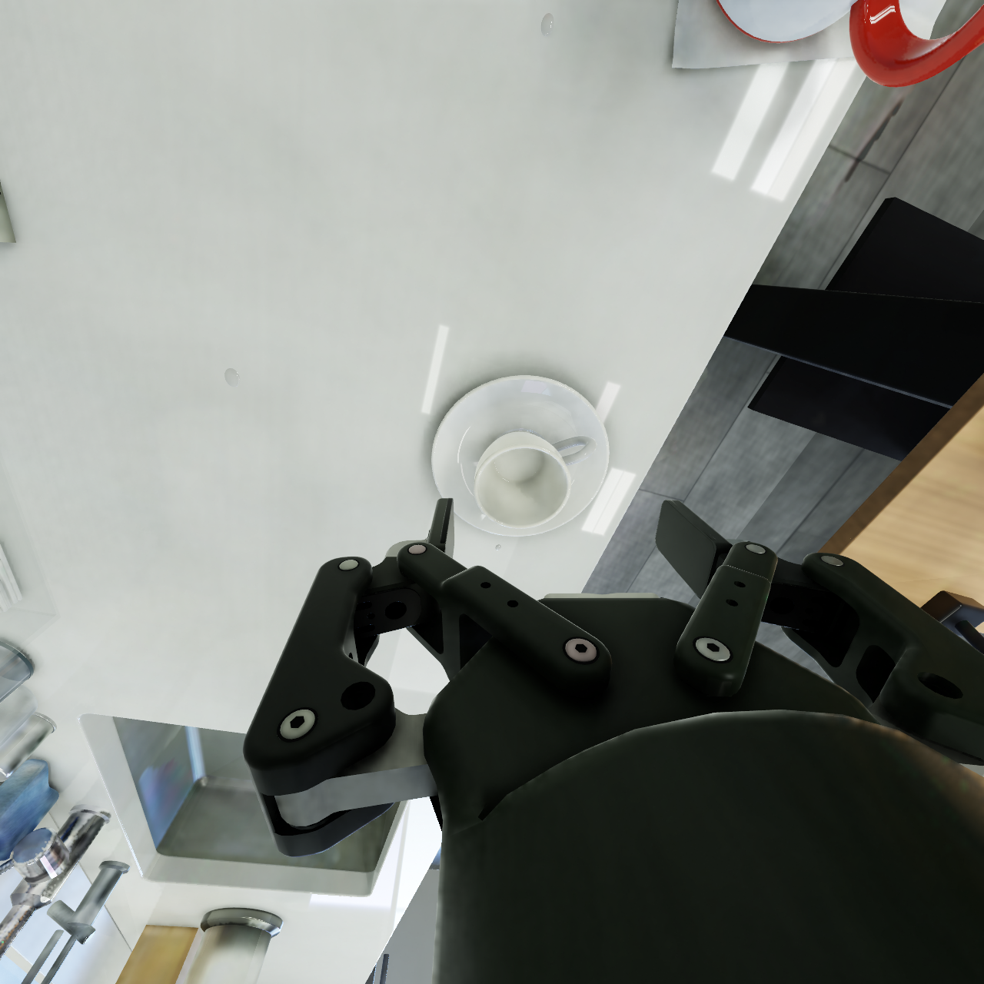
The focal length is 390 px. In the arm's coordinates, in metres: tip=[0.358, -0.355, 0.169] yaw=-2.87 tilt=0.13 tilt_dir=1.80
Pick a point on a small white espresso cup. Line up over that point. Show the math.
Small white espresso cup: pixel (513, 499)
Spot straight below the gripper: (527, 417)
Error right in the image: about -0.009 m
Error up in the image: about -0.056 m
Image right, in the arm's axes = (cos(yaw), sin(yaw)) = (cos(-2.87), sin(-2.87)) = (-0.963, -0.268)
Image up, in the arm's axes = (-sin(yaw), cos(yaw)) = (0.268, -0.963)
Move = error right * image right + error up * image up = -0.009 * (-0.963, -0.268) + (-0.056) * (0.268, -0.963) = (-0.006, 0.056) m
Goal = tip + move = (0.358, -0.355) + (-0.006, 0.056) = (0.352, -0.299) m
Distance to move = sqrt((-0.006)^2 + 0.056^2) = 0.056 m
Already lined up (within 0.02 m)? 0.056 >= 0.02, so no
